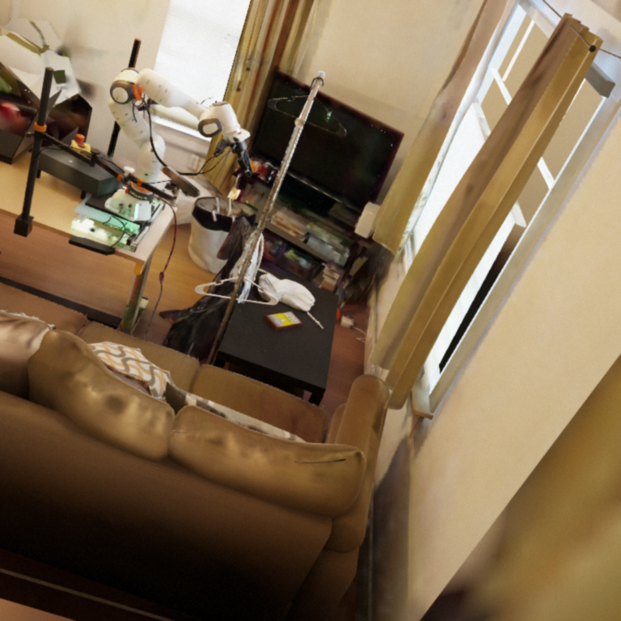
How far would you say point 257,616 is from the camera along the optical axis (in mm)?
2739

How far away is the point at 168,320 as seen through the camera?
4.315m

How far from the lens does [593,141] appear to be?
245.8cm

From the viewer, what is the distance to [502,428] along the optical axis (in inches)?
94.88

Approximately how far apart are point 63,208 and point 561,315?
7.811 ft

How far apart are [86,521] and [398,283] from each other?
2640 millimetres

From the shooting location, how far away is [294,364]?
363.6 centimetres

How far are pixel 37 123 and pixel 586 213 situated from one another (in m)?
2.202

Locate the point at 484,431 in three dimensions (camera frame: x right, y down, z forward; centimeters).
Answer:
(60.3, 41.9, 254.1)

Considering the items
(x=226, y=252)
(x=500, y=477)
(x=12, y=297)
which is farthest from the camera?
(x=226, y=252)

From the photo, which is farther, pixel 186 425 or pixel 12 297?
pixel 12 297

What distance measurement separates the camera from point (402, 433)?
3468 mm

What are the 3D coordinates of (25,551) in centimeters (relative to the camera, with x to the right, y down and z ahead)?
(-106.0, 89.4, 272.8)

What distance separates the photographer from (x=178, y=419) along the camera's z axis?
249.4 centimetres

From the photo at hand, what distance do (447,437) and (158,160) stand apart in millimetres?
1748

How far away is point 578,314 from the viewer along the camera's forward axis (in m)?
2.172

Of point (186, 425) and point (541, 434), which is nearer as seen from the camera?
point (541, 434)
